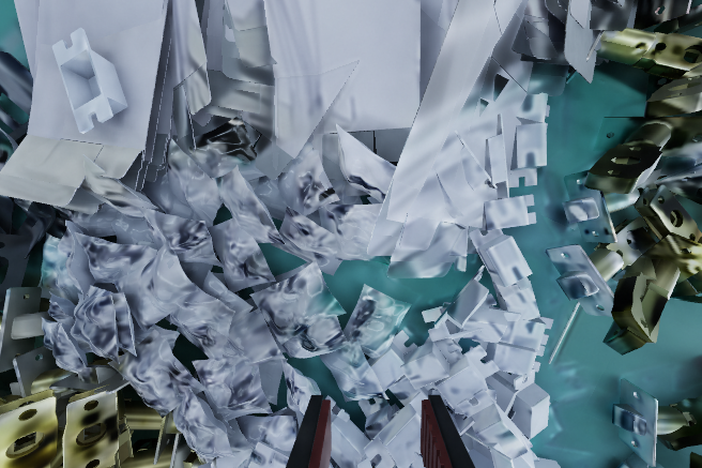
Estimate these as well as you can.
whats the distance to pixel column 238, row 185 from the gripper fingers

~14.5 centimetres.

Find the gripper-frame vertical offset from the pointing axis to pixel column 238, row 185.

Up: 9.6 centimetres.

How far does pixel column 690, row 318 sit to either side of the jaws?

Right: 29.0 centimetres.

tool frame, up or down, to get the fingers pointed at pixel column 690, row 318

Down.

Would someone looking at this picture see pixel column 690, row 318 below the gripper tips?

No.

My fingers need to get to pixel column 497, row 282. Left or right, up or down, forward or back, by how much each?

Right: 10.2 centimetres; up: 2.2 centimetres; forward: 10.3 centimetres.

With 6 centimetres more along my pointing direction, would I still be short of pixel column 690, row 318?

Yes.

